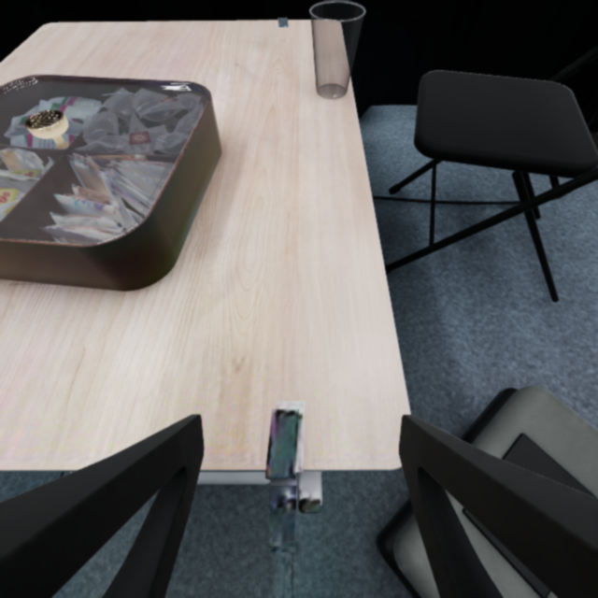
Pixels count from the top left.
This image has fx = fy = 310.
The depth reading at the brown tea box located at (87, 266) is 10 inches.
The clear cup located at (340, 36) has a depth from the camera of 15 inches.
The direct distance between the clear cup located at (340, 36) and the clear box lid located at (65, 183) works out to 14 inches.
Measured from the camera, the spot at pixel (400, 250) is 44 inches away.
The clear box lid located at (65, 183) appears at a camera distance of 11 inches.
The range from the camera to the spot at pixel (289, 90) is 19 inches.
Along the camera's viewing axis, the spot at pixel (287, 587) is 25 inches out.
